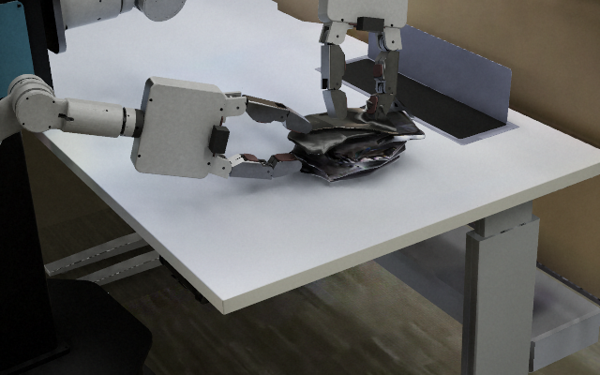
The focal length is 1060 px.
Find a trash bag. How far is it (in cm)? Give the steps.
Position in the image: (319, 138)
Endpoints: (292, 141), (385, 114)
Size in the image = √((385 − 292)² + (141 − 114)²) = 97 px
Physical size ≈ 17.0 cm
Distance = focal length × physical size ÷ size in the image = 1060 × 17.0 ÷ 97 = 185.8 cm
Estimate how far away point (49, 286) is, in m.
2.526
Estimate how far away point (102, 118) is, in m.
1.656
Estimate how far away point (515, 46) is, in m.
2.085
